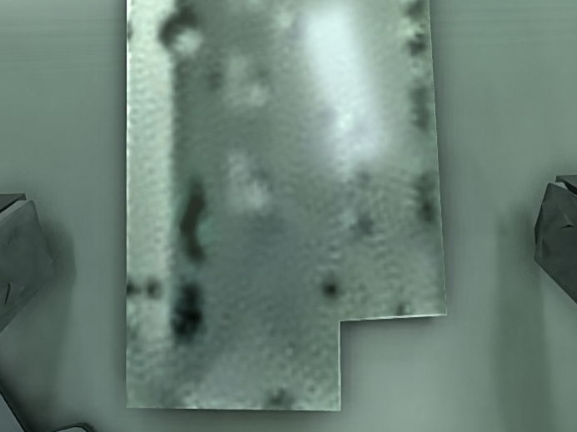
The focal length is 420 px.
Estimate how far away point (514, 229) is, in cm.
8.4
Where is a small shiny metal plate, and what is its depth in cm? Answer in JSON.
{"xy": [313, 126], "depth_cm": 7.9}
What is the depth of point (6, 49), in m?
0.090
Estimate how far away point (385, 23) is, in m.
0.081
